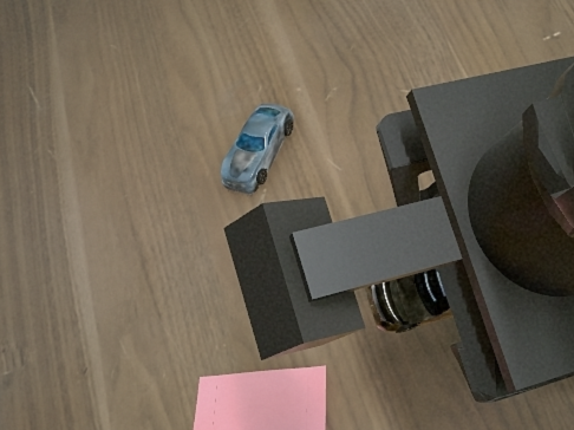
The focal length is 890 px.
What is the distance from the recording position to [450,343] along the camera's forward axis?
49.6 cm

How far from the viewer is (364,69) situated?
24.67 inches

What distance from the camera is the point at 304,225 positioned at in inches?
10.36

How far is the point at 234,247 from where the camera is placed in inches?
10.63

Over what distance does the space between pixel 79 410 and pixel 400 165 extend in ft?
0.975

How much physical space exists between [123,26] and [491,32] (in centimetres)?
28.9

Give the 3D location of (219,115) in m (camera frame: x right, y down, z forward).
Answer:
(-0.048, -0.071, 0.633)

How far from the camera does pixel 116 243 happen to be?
589 mm

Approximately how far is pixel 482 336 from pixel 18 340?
361mm

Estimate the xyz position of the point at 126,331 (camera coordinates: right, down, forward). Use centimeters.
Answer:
(-9.8, 7.2, 54.9)

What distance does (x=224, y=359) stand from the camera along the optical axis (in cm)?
52.3

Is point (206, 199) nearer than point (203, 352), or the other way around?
point (203, 352)

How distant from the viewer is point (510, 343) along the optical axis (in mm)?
273

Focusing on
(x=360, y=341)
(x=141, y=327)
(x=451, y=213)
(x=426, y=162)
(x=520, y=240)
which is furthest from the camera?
(x=141, y=327)

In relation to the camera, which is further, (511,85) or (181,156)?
(181,156)

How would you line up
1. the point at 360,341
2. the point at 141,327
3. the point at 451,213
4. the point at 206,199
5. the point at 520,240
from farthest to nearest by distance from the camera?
1. the point at 206,199
2. the point at 141,327
3. the point at 360,341
4. the point at 451,213
5. the point at 520,240

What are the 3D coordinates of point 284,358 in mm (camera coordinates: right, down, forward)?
(-2, 83, 515)

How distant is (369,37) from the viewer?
25.31 inches

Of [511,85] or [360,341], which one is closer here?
[511,85]

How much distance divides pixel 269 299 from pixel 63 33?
1.715 ft

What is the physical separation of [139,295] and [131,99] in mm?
170

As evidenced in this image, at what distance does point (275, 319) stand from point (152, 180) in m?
0.370

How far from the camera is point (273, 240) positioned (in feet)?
0.835
